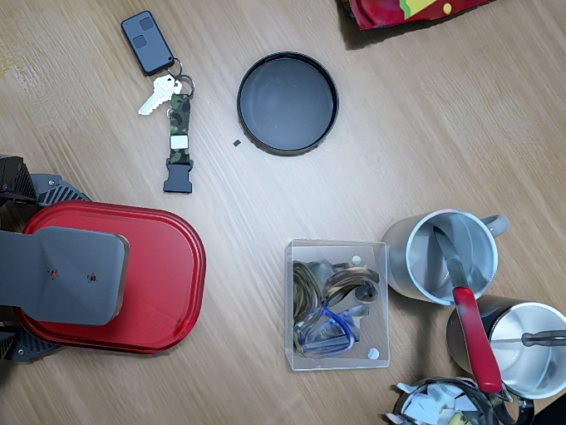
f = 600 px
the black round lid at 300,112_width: 100 millimetres
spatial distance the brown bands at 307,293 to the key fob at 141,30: 299 millimetres
